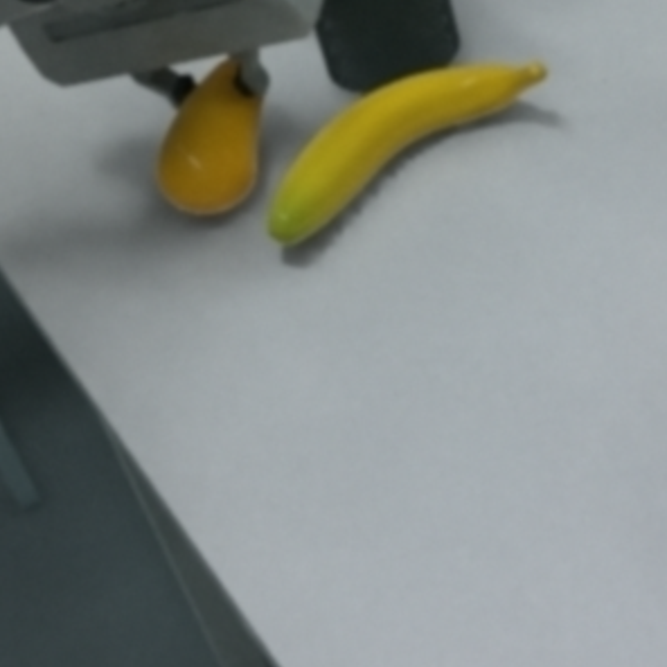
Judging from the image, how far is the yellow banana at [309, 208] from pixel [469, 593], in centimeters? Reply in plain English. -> Straight line: 27.9cm.
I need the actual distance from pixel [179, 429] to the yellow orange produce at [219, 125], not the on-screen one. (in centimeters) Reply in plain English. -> It comes to 22.0cm.
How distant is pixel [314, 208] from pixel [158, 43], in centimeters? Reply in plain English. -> 14.9cm or so.
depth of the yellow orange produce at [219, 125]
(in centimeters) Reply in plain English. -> About 88.8cm.
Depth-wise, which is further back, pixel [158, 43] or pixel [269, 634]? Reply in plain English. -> The more distant is pixel [158, 43].
